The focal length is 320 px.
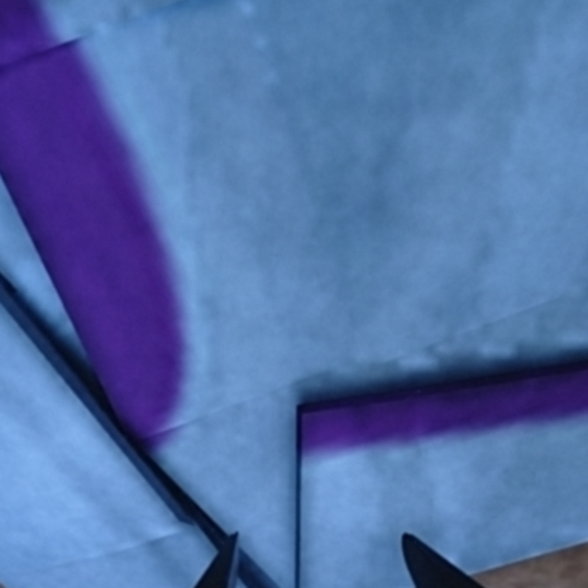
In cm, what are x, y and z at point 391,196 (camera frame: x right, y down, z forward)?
(2.0, -2.1, 7.1)

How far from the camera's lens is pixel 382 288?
79 millimetres

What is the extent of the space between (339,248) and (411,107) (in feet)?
0.10

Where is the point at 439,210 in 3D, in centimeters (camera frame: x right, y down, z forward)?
(3.1, -1.8, 7.4)

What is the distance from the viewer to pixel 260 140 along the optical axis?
63 millimetres

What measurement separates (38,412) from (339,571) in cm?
10.1

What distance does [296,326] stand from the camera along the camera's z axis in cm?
8.0

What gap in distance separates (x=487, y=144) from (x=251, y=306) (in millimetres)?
60

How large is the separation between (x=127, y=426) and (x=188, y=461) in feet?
0.07

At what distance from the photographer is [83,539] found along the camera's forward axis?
3.64 inches

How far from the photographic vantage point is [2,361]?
0.07m

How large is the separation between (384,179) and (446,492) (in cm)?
8.9

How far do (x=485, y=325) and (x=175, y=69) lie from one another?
91 millimetres

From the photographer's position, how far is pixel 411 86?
2.53 inches

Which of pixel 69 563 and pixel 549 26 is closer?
pixel 549 26

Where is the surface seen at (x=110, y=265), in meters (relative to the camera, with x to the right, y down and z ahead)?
(-0.041, -0.006, 0.068)

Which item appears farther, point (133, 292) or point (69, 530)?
point (69, 530)

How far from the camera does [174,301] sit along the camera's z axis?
0.239ft

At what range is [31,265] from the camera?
0.07 meters

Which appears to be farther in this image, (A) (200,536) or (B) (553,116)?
(A) (200,536)

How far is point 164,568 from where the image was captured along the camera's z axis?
0.10 meters
